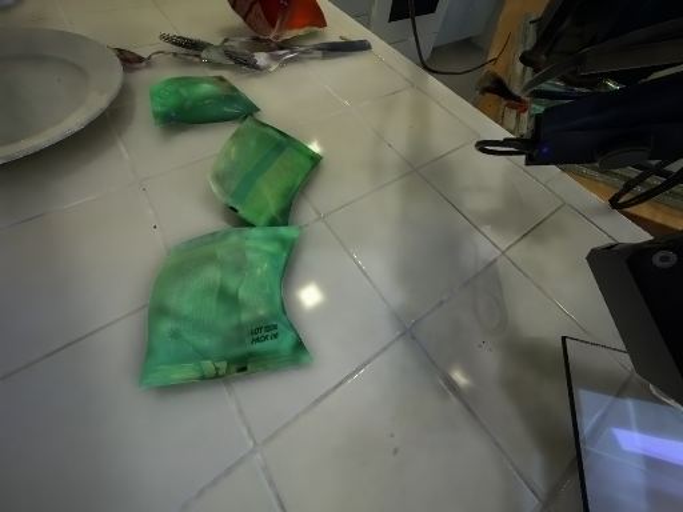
the metal spoon at 134,58 depth beyond the spot at pixel 155,392: 14.0 cm
the spot at pixel 623,322 depth from viewpoint: 9.4 cm
d_depth(the metal utensil at 260,63, the green packet at 196,287): 15.2 cm
the spot at pixel 18,43 vs the spot at pixel 202,240 nearer: the spot at pixel 202,240
point-to-point distance the metal spoon at 134,58–the green packet at 196,287: 32.3 cm
distant one of the spot at pixel 250,72, the spot at pixel 60,174: the spot at pixel 250,72
